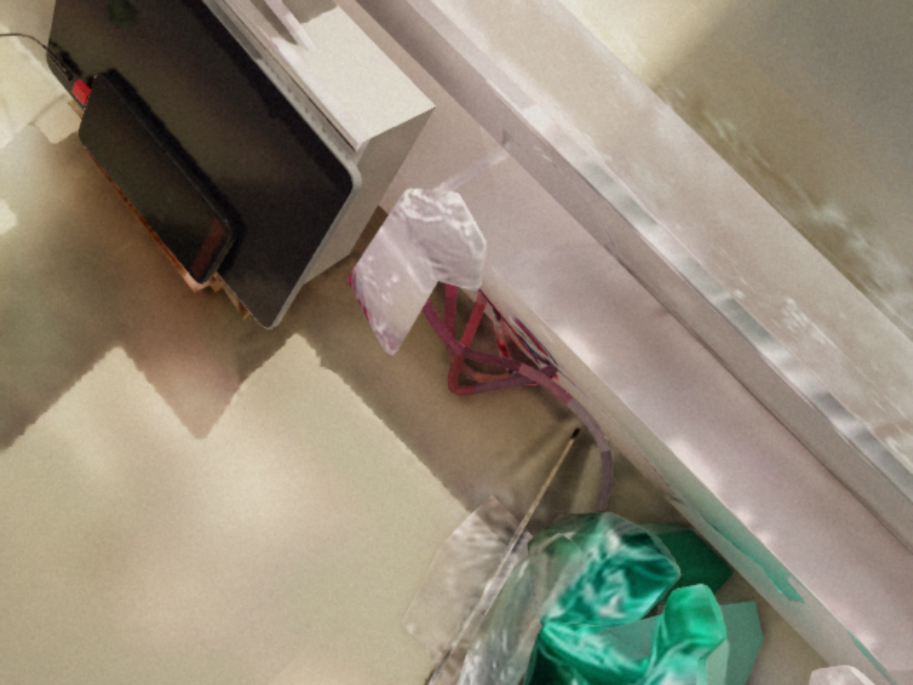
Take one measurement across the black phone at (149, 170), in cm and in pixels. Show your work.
Real size ≈ 16.5 cm
Opposite edges: (88, 96), (222, 260)
Apparent size = sqrt((222 - 88)^2 + (260 - 96)^2) = 212 px
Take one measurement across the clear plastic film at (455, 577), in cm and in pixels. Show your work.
Real size ≈ 12.6 cm
Opposite edges: (418, 643), (499, 502)
Apparent size = sqrt((499 - 418)^2 + (643 - 502)^2) = 163 px
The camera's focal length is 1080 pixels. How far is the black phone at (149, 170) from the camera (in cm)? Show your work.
Depth = focal length * real size / apparent size = 1080 * 16.5 / 212 = 84.1 cm
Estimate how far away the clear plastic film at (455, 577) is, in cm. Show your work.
Depth = focal length * real size / apparent size = 1080 * 12.6 / 163 = 83.5 cm
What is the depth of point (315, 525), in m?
0.85
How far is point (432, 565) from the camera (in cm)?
84.8
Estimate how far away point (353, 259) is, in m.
0.89
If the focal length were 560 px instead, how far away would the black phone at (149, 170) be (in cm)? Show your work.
Depth = focal length * real size / apparent size = 560 * 16.5 / 212 = 43.6 cm
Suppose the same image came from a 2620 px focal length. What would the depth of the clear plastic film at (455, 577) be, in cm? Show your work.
Depth = focal length * real size / apparent size = 2620 * 12.6 / 163 = 202.5 cm
